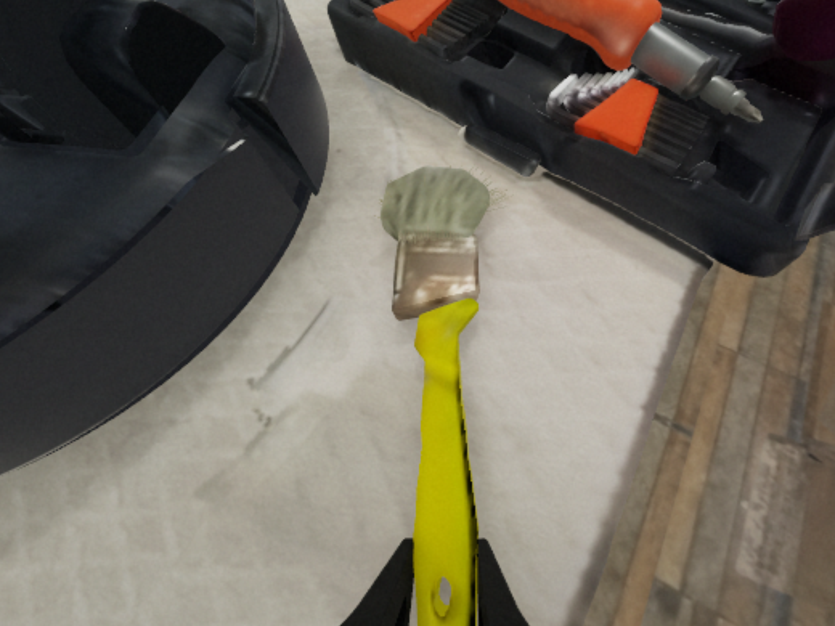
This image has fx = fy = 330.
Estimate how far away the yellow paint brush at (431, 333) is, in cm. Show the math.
Physical span ≈ 17.5 cm
Edge pixels: (417, 608), (440, 167)
Span in pixels = sqrt((440 - 417)^2 + (608 - 167)^2) = 442 px
Depth = focal length * physical span / span in pixels = 330 * 17.5 / 442 = 13.1 cm
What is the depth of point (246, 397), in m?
0.139
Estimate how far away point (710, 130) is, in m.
0.163
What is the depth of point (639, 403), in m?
0.136
